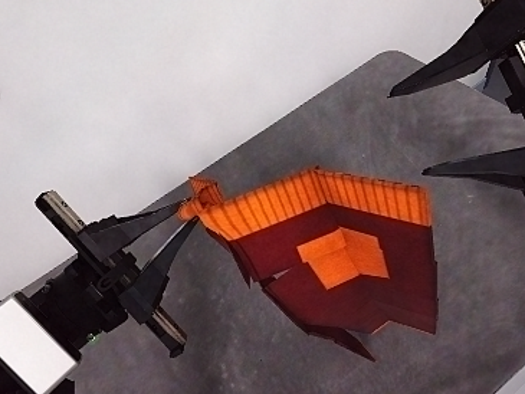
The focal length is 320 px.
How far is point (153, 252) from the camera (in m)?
0.842
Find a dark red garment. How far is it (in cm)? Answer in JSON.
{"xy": [373, 249], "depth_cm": 25.8}
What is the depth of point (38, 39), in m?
0.577
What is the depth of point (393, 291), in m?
0.317
